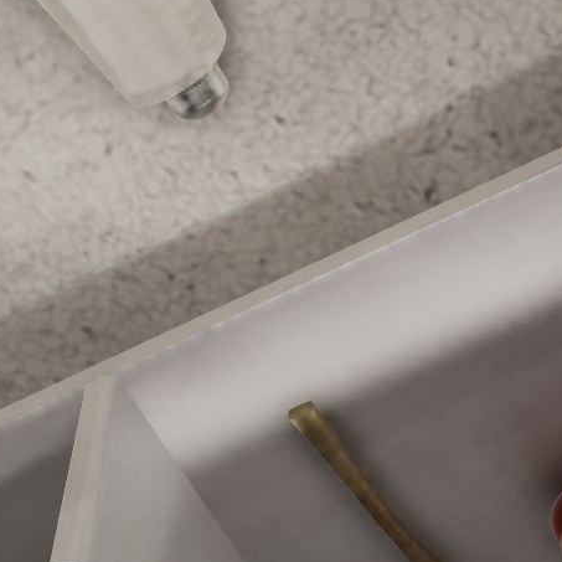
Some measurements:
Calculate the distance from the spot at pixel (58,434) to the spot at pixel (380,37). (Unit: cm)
Roughly 17.9 cm in a straight line.

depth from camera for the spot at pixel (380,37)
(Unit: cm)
About 36.6 cm from the camera.

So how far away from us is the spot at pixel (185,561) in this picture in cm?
Somewhere near 27.4 cm.

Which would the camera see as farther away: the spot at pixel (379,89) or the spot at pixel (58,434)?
That's the spot at pixel (379,89).

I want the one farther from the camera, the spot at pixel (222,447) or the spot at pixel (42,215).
the spot at pixel (42,215)

